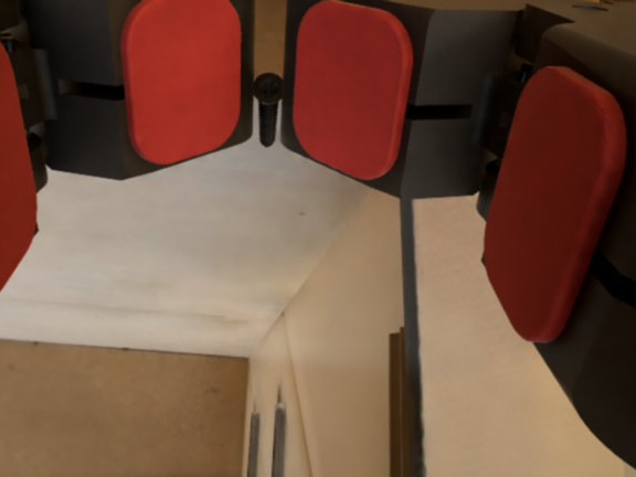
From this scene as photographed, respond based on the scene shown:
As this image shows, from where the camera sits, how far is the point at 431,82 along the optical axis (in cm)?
10.9

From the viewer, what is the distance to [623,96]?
64 millimetres

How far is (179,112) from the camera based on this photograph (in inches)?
4.72

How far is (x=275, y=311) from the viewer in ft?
2.297

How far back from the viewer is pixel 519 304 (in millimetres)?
81

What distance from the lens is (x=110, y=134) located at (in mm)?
114

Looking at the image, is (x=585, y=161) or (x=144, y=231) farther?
(x=144, y=231)

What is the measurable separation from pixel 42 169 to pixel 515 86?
9.5 centimetres

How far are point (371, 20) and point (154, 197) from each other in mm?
328

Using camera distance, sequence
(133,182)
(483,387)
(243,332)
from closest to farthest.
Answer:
(483,387)
(133,182)
(243,332)

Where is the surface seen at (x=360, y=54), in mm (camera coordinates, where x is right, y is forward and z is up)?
(8, 113, 36)

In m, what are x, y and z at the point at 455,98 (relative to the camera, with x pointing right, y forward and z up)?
(0.027, 0.112, 0.027)

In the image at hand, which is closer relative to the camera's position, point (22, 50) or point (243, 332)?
point (22, 50)

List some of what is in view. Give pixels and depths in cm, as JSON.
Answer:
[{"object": "black screw", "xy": [266, 108], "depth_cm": 15.0}]

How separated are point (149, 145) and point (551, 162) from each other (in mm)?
78

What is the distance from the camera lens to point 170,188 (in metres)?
0.395

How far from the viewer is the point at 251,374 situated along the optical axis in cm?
92.5

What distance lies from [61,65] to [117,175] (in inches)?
0.94
